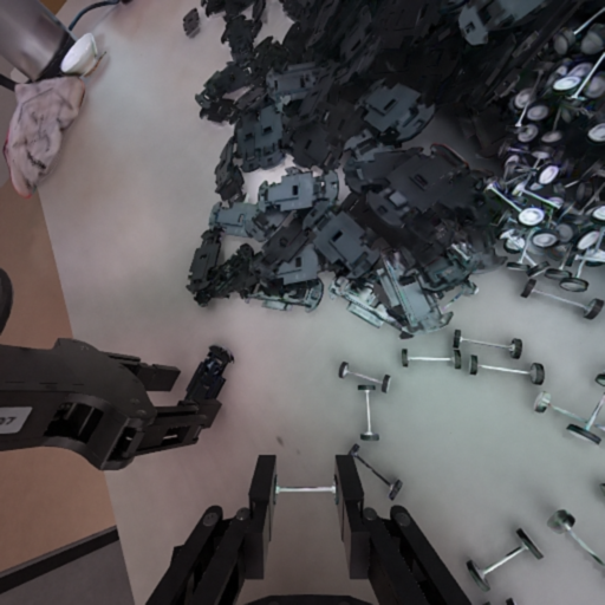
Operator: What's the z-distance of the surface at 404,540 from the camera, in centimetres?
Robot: 8.2 cm
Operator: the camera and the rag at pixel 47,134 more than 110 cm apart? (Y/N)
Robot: N
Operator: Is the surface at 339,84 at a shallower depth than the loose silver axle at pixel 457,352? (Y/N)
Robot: N
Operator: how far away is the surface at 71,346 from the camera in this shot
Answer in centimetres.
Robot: 15.4 cm
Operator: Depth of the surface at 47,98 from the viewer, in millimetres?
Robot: 547 mm
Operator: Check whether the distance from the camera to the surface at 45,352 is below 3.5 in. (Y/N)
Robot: N
